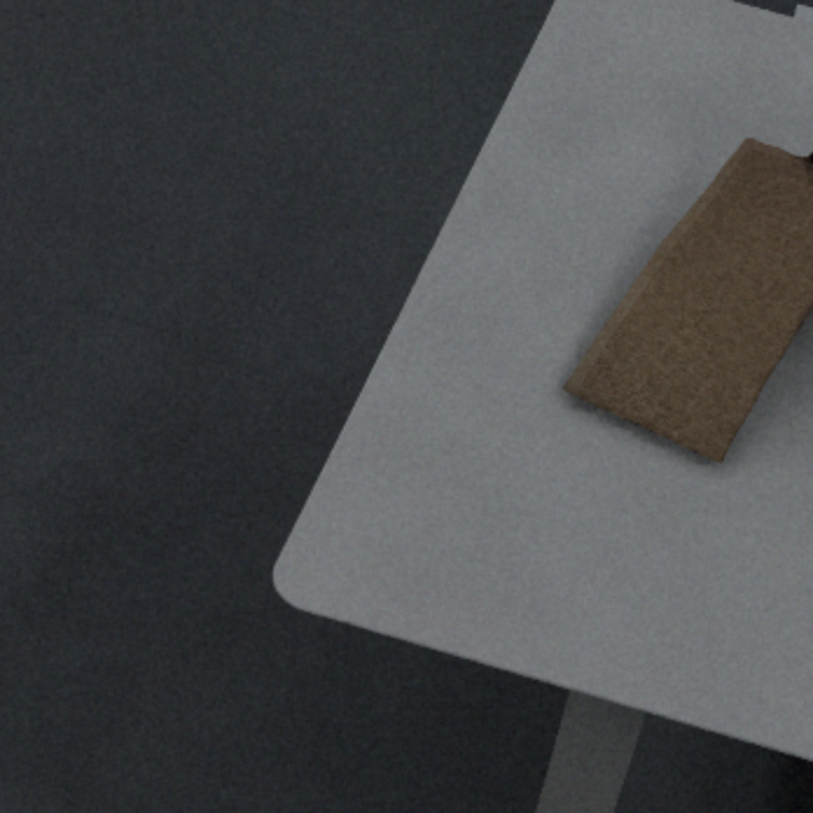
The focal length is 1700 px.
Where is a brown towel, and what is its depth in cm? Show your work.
Position in the image: (734, 297)
Edges: (656, 248), (796, 334)
Size in the image = √((796 − 656)² + (334 − 248)²) = 164 px
Actual size ≈ 16.9 cm
Distance from the camera = focal length × actual size ÷ size in the image = 1700 × 16.9 ÷ 164 = 175.2 cm
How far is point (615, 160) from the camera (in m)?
1.94
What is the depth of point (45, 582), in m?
2.37
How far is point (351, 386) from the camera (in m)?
2.75
